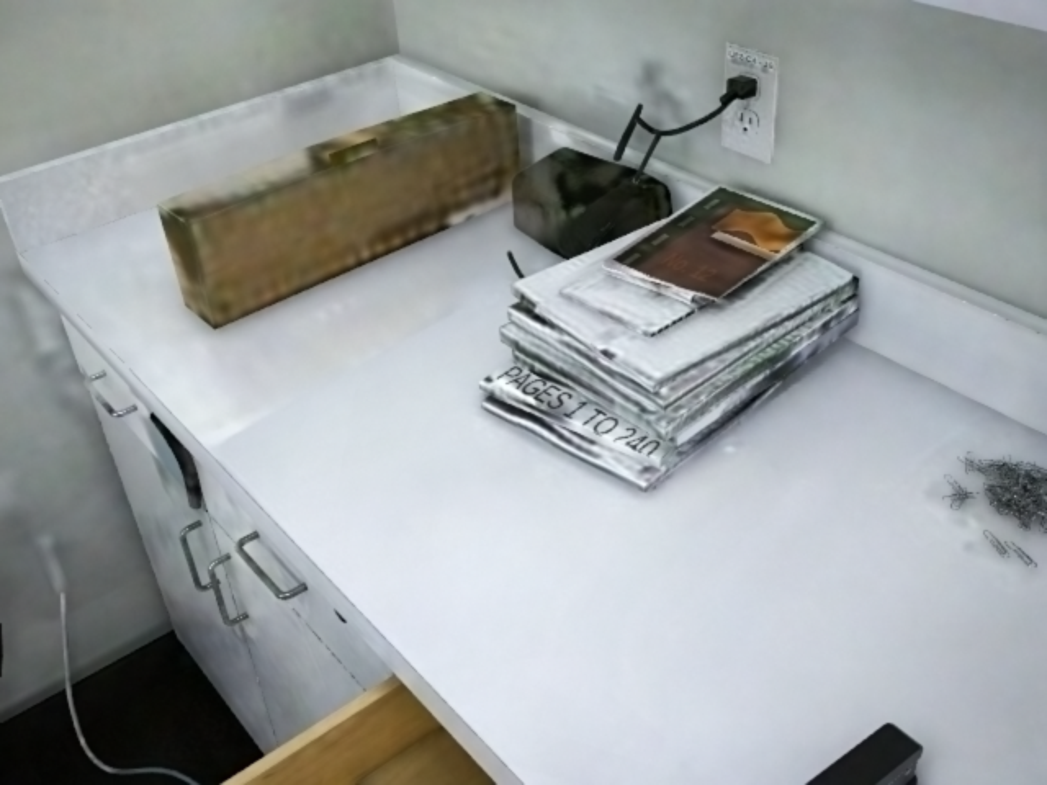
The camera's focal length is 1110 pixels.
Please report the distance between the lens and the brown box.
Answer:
4 ft
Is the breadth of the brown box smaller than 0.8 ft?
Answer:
Yes
